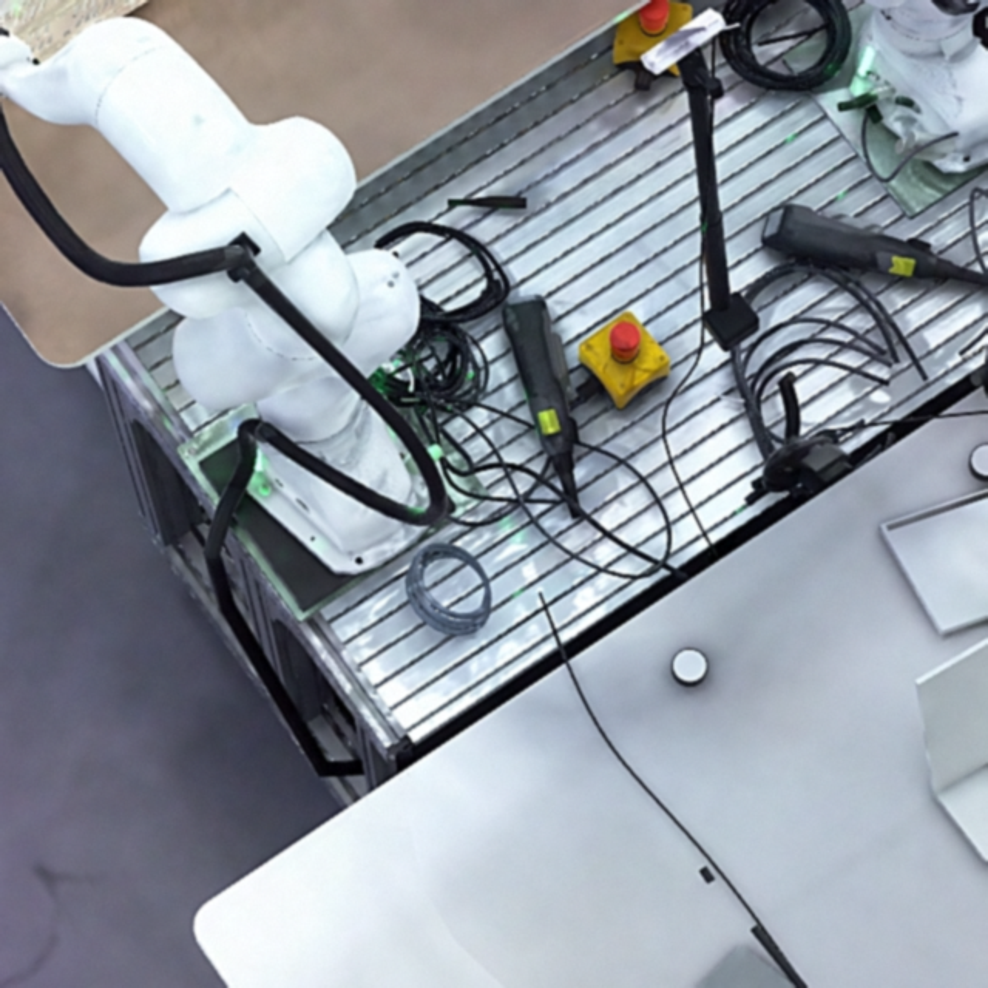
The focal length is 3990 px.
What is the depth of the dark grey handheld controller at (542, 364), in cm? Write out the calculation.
Real size ≈ 20.4 cm
Endpoints: (520, 296), (575, 467)
Size in pixels = sqrt((575 - 520)^2 + (467 - 296)^2) = 180 px
Distance from the camera = focal length * real size / size in pixels = 3990 * 20.4 / 180 = 452.2 cm
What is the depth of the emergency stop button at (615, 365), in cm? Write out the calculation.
Real size ≈ 10.2 cm
Endpoints: (577, 393), (653, 339)
Size in pixels = sqrt((653 - 577)^2 + (393 - 339)^2) = 93 px
Distance from the camera = focal length * real size / size in pixels = 3990 * 10.2 / 93 = 437.6 cm
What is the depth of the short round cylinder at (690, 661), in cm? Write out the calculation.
Real size ≈ 4.1 cm
Endpoints: (690, 648), (690, 686)
Size in pixels = 686 - 648 = 38 px
Distance from the camera = focal length * real size / size in pixels = 3990 * 4.1 / 38 = 430.5 cm
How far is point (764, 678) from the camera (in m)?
4.167
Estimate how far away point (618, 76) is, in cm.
454.8
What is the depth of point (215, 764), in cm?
506.6
